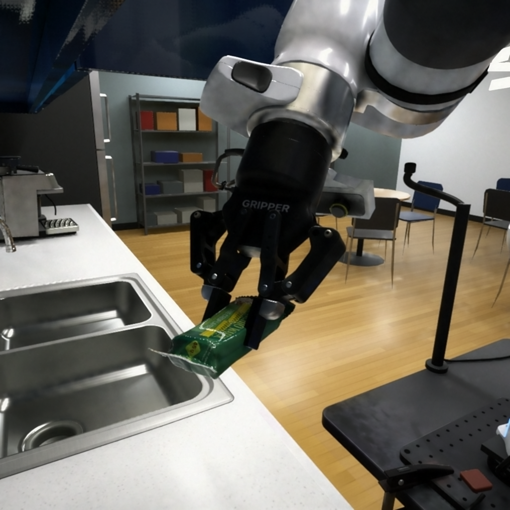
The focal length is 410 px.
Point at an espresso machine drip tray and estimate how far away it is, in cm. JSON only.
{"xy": [51, 226], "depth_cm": 195.5}
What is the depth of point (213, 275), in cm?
32.5
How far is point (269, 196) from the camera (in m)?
0.334
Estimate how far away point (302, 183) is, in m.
0.315
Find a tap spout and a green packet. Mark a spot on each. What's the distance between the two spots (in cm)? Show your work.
Tap spout: pixel (7, 236), depth: about 101.4 cm
Green packet: pixel (219, 346), depth: about 27.1 cm
Gap across the image: about 60.2 cm
Depth gap = 101.4 - 27.1 = 74.3 cm
Distance = sqrt(gap across the image^2 + depth gap^2) = sqrt(60.2^2 + 74.3^2) = 95.6 cm
